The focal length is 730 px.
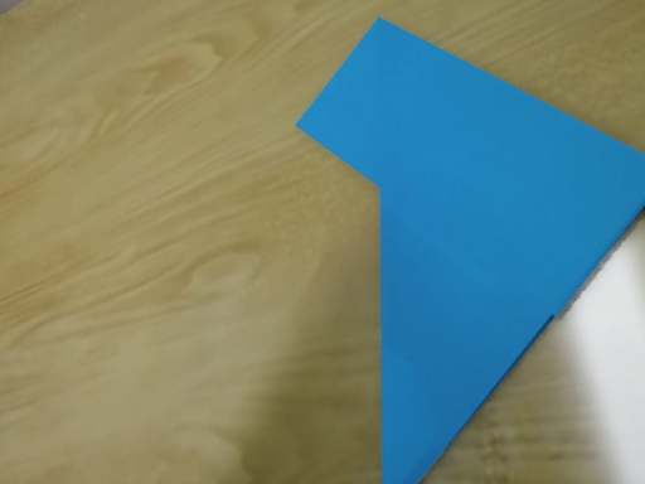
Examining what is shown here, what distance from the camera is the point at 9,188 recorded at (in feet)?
1.974

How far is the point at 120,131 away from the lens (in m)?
0.552

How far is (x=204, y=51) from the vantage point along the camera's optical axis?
533 millimetres

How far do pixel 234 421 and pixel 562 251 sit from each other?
198 millimetres

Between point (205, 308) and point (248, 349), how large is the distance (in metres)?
0.045

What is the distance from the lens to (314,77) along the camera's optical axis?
1.533 ft

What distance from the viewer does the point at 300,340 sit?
403mm

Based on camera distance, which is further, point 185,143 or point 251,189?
point 185,143

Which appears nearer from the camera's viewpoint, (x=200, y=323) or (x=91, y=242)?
(x=200, y=323)

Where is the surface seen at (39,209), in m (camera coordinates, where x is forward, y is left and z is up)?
(0.570, 0.220, 0.025)

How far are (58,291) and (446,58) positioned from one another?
0.314 metres

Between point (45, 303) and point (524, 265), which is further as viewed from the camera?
point (45, 303)

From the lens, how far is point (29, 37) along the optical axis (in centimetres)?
67.1

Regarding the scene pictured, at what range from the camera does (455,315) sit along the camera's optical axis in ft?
1.172

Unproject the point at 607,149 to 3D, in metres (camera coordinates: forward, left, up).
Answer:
(0.345, -0.135, 0.044)

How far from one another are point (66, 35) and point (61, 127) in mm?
99

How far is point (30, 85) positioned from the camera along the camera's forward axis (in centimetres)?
64.1
